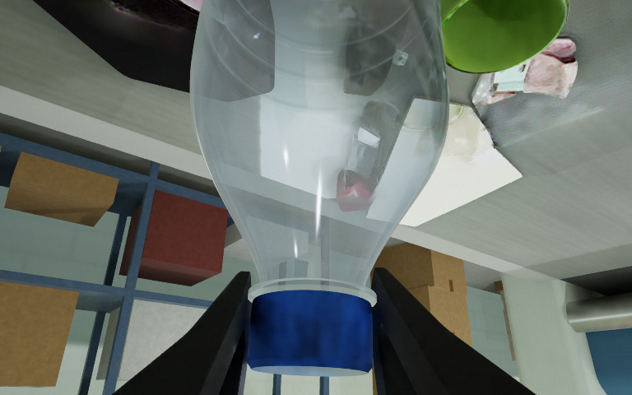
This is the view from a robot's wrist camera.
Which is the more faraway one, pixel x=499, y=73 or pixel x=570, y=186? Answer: pixel x=570, y=186
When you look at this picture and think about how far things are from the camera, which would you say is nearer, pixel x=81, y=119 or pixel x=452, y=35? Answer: pixel x=452, y=35
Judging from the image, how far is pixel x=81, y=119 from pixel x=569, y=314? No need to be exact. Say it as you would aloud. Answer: one hundred seventeen centimetres
